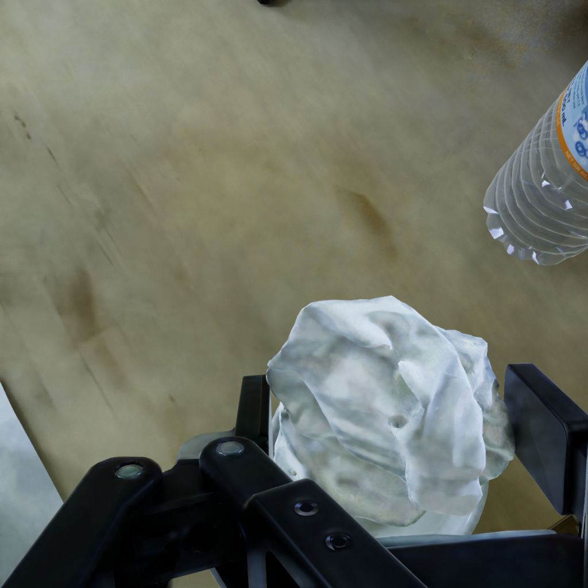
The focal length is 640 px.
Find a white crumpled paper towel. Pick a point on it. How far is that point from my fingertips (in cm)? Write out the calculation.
Where the fingertips would meet: pixel (384, 393), depth ≈ 17.5 cm
White crumpled paper towel: pixel (395, 403), depth ≈ 13.1 cm
Ahead = object depth - fingertip depth = 13.1 - 17.5 = -4.4 cm
Right of the fingertips ≈ -0.4 cm
Down from the fingertips ≈ -0.5 cm
Total distance = √(ahead² + right² + down²) = √((-4.4)² + (-0.4)² + (-0.5)²) = 4.4 cm
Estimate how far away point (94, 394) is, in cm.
33.4
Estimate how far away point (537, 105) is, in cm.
38.5
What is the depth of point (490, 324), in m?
0.351
